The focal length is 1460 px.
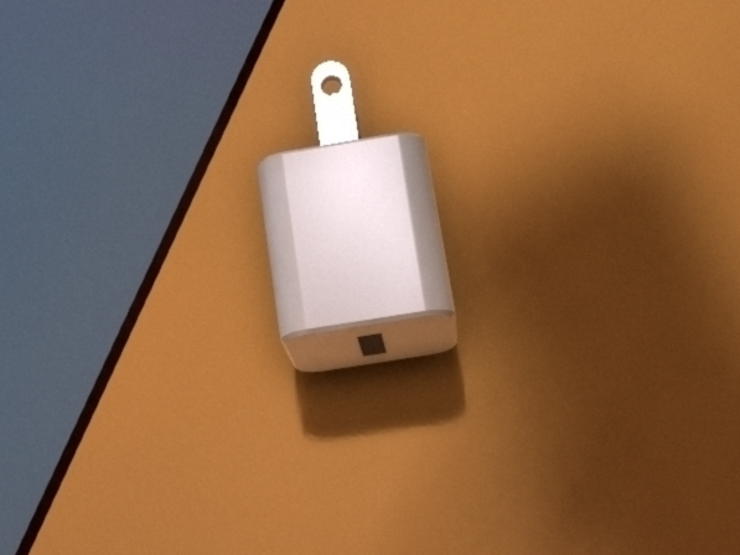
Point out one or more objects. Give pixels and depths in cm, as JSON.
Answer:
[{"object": "white charger plug", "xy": [342, 214], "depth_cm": 21.3}]

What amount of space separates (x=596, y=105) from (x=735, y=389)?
0.168 ft

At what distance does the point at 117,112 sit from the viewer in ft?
0.818

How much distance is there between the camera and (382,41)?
0.818 ft

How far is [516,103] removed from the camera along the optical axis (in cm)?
24.4

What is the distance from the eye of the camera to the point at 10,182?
247 mm

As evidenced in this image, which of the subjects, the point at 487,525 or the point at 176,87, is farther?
the point at 176,87

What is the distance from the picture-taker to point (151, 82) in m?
0.250

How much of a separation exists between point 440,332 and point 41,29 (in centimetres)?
9.4

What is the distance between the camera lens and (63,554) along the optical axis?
0.750 feet

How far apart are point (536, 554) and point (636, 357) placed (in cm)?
3.4

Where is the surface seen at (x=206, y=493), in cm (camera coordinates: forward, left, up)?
(23.0, 2.6, -3.4)

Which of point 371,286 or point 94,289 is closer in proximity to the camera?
point 371,286

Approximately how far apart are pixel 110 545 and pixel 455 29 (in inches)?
4.05

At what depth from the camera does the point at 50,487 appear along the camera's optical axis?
242mm

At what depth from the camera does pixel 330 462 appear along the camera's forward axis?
22.9cm

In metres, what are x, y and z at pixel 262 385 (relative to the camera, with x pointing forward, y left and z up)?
(0.234, 0.017, -0.017)
